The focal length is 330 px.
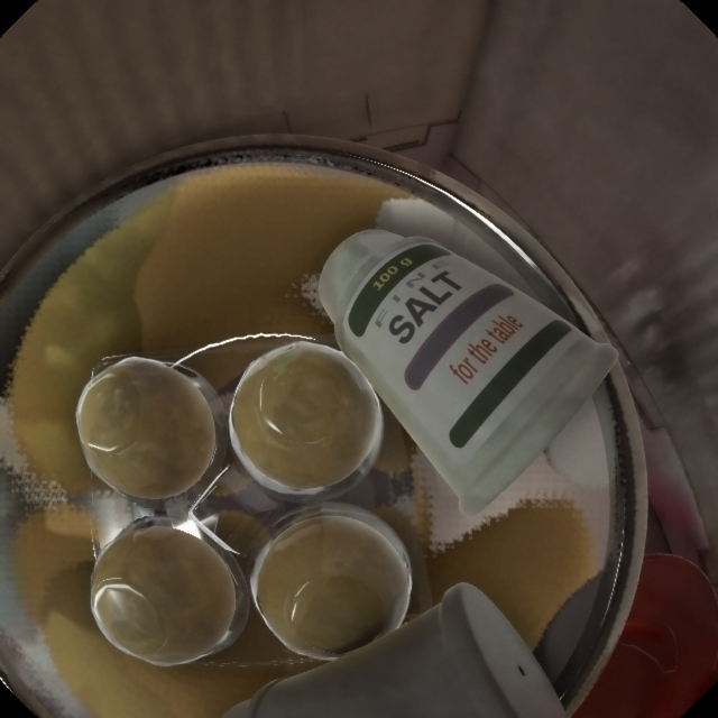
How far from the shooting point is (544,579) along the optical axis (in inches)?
2.44

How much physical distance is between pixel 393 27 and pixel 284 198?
0.271ft

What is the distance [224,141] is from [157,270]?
0.050 meters

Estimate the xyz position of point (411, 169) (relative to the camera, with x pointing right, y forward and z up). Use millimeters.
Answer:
(14, 78, 50)

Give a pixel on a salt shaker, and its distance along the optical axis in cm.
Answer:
(424, 329), 5.7 cm

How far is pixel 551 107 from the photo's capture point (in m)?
0.093

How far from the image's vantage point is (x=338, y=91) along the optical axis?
98 mm

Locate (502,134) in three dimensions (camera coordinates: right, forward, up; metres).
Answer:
(0.068, 0.122, 0.107)

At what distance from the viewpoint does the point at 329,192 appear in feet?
0.291

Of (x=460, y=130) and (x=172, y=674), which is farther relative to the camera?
(x=460, y=130)

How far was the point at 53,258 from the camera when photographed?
0.069 m

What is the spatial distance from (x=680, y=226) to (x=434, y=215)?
0.097 m

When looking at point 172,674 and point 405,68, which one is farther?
point 405,68

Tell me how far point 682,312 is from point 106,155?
21.3 centimetres

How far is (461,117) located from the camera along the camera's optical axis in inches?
5.12

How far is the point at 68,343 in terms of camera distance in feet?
0.279

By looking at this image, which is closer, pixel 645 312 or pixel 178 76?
pixel 178 76

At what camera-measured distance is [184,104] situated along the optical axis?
7.2 cm
